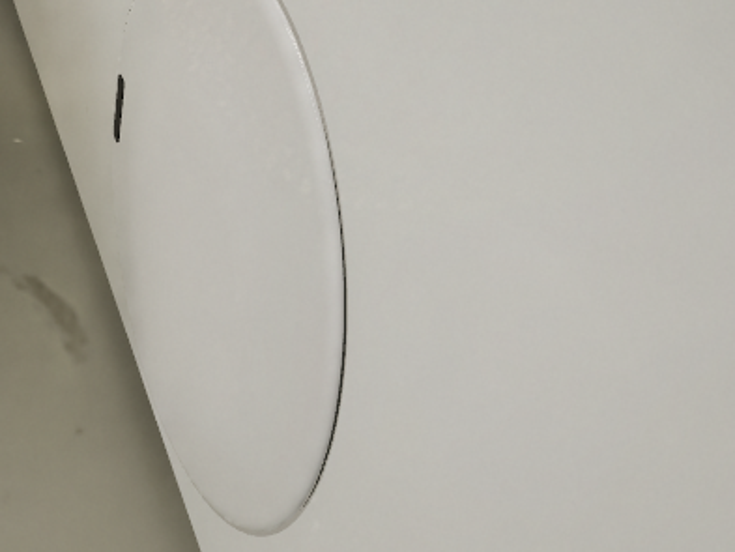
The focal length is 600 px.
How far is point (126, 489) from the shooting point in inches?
6.53

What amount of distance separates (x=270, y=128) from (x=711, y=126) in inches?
2.13

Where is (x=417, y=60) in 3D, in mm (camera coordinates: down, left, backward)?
(-20, -5, -57)

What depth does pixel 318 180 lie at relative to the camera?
0.072m

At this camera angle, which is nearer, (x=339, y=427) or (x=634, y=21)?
(x=634, y=21)

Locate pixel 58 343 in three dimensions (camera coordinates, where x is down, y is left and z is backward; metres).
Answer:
(0.022, 0.101, -0.188)

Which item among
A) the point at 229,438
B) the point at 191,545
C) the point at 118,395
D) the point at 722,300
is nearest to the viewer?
the point at 722,300

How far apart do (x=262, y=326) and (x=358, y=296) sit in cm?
2.5

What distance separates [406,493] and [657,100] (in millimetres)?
47

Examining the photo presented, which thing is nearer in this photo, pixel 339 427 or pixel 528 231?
pixel 528 231

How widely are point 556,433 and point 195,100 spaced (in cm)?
7.8

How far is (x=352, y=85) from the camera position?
66 millimetres

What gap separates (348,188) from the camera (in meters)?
0.069

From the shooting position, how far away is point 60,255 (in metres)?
0.214

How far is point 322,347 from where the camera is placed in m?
0.076

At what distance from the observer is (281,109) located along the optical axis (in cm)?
7.6

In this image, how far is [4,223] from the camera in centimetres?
21.3
